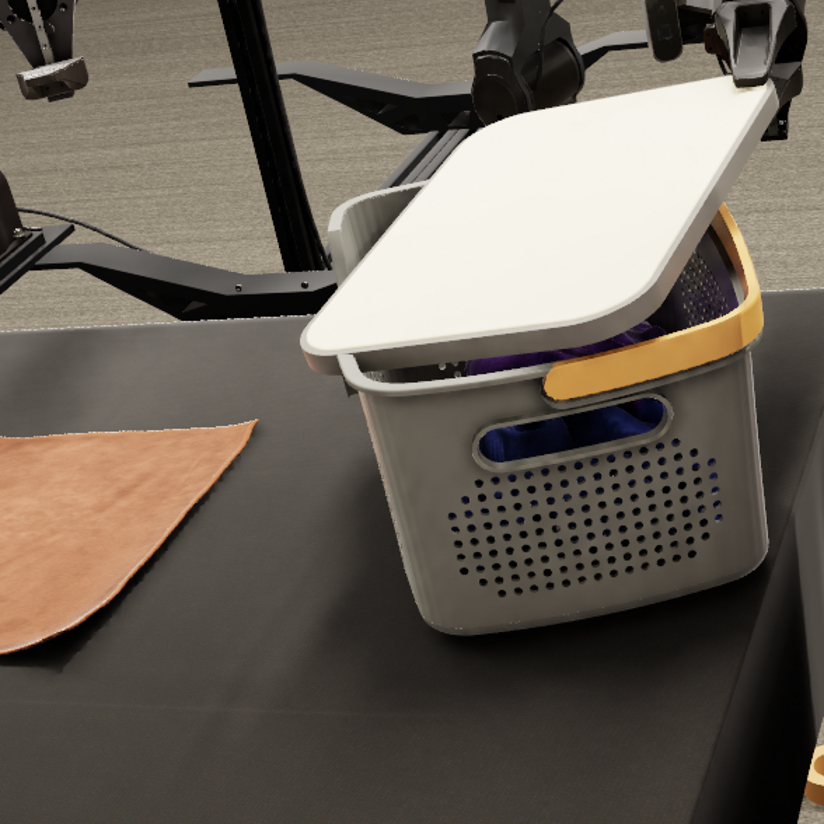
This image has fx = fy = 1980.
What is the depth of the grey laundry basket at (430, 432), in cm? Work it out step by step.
True span ≈ 23.7 cm
Opposite edges: (388, 503), (753, 383)
Span in pixels = sqrt((753 - 388)^2 + (503 - 383)^2) = 384 px
Depth = focal length * true span / span in pixels = 1980 * 23.7 / 384 = 122.2 cm
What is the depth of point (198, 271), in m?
1.993
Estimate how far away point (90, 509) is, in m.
1.539
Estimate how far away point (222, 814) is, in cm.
116.8
